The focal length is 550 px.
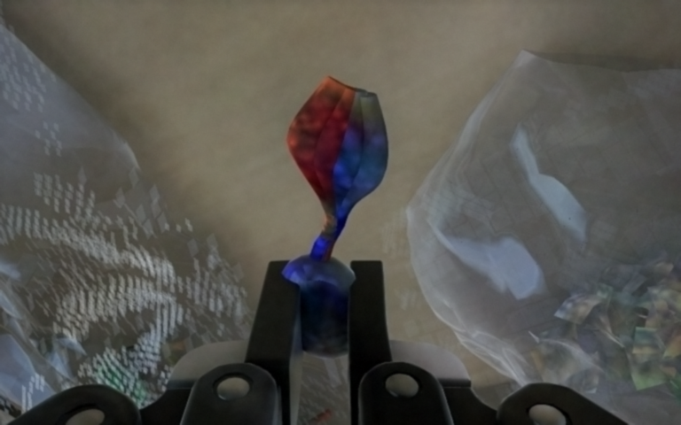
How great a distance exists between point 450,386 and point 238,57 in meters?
0.110

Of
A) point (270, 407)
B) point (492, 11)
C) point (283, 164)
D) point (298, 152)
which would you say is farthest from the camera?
point (283, 164)

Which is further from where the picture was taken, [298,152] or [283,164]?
[283,164]

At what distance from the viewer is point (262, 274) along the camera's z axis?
207mm

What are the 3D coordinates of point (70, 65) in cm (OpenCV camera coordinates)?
(-7.7, -4.2, 15.8)

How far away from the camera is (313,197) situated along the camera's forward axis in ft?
0.610

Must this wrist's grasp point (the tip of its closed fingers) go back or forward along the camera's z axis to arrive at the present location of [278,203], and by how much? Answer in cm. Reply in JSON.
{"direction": "forward", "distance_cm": 6.4}

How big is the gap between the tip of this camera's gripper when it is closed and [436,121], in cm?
7.4

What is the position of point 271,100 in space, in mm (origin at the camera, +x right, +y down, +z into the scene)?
(-21, -33, 165)

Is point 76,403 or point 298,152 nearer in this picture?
point 76,403

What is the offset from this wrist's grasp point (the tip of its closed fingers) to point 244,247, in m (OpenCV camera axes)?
(-0.031, -0.007, 0.076)

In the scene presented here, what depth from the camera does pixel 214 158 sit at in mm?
177

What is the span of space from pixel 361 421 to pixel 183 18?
4.75 inches

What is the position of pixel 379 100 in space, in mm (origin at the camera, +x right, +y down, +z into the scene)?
(12, -34, 165)

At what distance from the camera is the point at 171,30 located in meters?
0.152

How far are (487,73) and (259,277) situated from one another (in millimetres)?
109

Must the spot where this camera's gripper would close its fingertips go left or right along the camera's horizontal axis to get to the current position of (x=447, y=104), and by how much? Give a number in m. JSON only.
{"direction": "right", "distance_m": 0.036}

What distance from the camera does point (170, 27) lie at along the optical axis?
0.152 m

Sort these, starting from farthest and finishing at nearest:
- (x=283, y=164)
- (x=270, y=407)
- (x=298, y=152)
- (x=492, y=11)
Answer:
(x=283, y=164) → (x=492, y=11) → (x=298, y=152) → (x=270, y=407)

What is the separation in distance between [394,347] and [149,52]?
11.2 cm

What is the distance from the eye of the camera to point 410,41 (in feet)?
0.506

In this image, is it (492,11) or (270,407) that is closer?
(270,407)

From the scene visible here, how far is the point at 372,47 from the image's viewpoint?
0.155 meters

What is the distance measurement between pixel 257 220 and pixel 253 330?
10.0cm

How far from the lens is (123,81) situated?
0.161 m

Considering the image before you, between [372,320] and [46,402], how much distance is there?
51 mm

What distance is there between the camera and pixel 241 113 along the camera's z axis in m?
0.167
